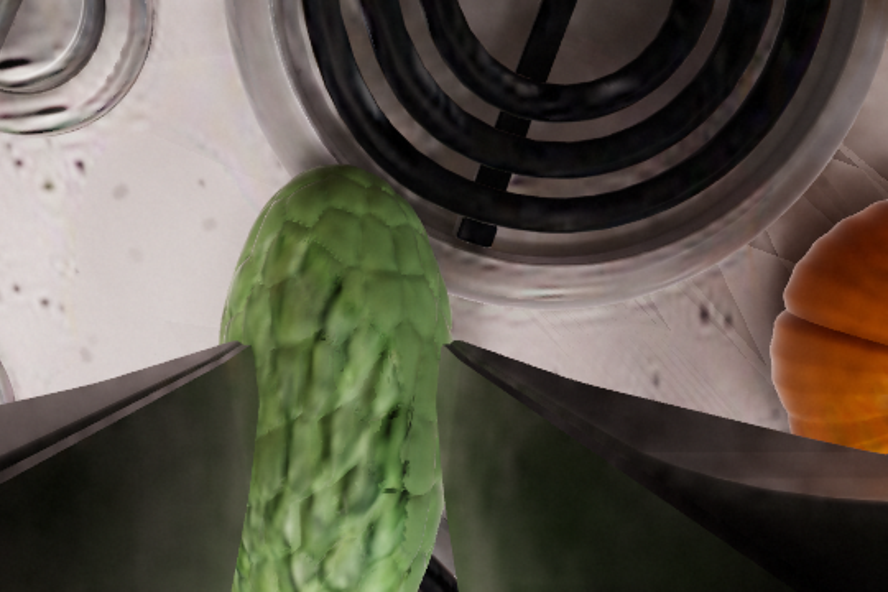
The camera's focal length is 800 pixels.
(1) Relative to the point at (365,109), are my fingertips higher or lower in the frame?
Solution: Lower
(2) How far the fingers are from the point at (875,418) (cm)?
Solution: 9.7 cm
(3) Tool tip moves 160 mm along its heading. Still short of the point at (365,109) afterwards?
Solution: No
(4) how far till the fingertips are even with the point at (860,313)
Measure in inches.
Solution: 1.2 in
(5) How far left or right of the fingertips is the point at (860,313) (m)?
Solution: Right: 0.087 m
